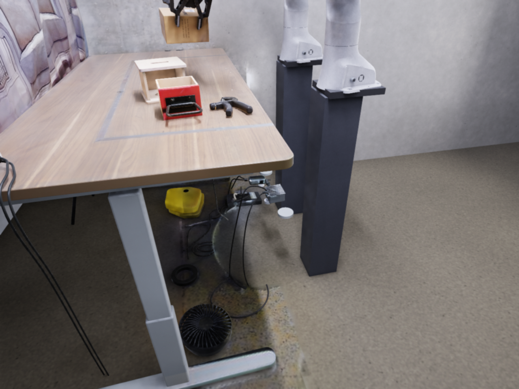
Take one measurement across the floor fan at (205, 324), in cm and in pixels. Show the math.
Physical span ~ 20.3 cm
Opposite edges: (205, 303), (205, 356)
Span in pixels = 356 - 303 = 53 px
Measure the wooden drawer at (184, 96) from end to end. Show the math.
Physical span ~ 11.7 cm
Opposite edges: (158, 100), (200, 94)
Span in pixels = sqrt((200 - 158)**2 + (100 - 94)**2) = 42 px
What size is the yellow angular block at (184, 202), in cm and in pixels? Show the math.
Physical span ~ 23.7 cm
Opposite edges: (165, 202), (203, 202)
Span in pixels = 203 - 165 = 38 px
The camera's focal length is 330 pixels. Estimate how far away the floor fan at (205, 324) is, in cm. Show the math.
Distance = focal length * physical span / span in pixels = 330 * 20.3 / 53 = 126.4 cm
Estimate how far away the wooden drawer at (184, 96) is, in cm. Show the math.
Distance = focal length * physical span / span in pixels = 330 * 11.7 / 42 = 91.9 cm
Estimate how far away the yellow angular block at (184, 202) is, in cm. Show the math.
Distance = focal length * physical span / span in pixels = 330 * 23.7 / 38 = 205.8 cm
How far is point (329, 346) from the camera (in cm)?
129.6
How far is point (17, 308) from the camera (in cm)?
147.5
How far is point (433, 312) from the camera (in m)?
1.42
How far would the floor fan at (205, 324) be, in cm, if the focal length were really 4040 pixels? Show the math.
Distance = focal length * physical span / span in pixels = 4040 * 20.3 / 53 = 1547.4 cm
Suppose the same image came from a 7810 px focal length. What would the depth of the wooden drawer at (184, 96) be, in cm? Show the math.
Distance = focal length * physical span / span in pixels = 7810 * 11.7 / 42 = 2175.6 cm
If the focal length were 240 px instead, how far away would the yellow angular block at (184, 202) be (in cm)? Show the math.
Distance = focal length * physical span / span in pixels = 240 * 23.7 / 38 = 149.7 cm
